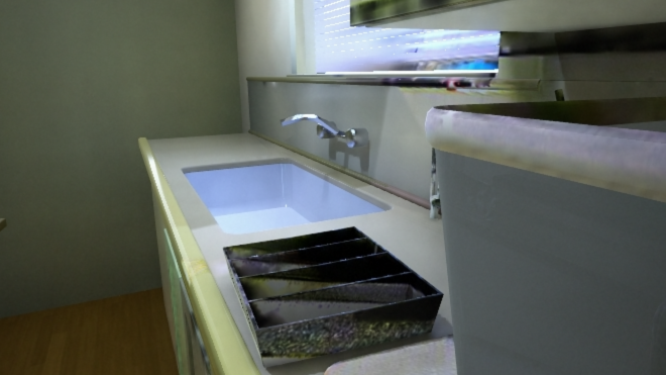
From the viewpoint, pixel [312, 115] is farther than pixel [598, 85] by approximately 66.6 cm.
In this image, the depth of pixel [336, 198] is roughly 134.9 cm.
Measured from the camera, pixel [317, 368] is 48.7 cm away.
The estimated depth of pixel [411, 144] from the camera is 107.8 cm.
